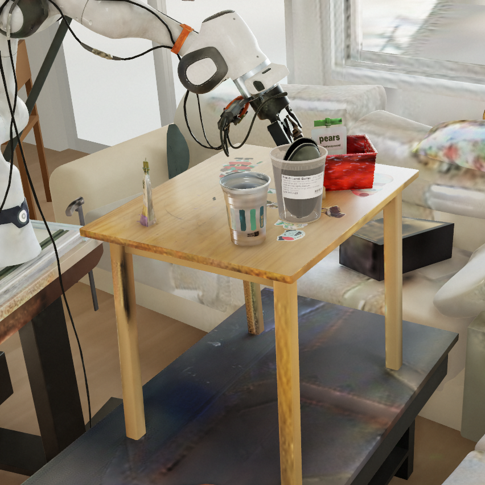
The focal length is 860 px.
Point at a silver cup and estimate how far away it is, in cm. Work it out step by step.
Pixel: (243, 192)
Edges: (244, 171), (244, 246)
Span in the image = 246 − 171 = 75 px
Real span ≈ 14.8 cm
Distance = focal length × real span / span in the image = 860 × 14.8 / 75 = 169.7 cm
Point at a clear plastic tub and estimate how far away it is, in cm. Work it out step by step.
Pixel: (289, 183)
Edges: (274, 182), (323, 185)
Span in the image = √((323 − 274)² + (185 − 182)²) = 49 px
Real span ≈ 9.9 cm
Distance = focal length × real span / span in the image = 860 × 9.9 / 49 = 173.8 cm
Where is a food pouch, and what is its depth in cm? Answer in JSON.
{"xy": [146, 217], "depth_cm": 174.8}
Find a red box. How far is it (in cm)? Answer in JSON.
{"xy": [357, 176], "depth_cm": 188.1}
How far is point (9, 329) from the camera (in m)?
2.048
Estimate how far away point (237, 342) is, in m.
2.373
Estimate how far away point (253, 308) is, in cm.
236.1
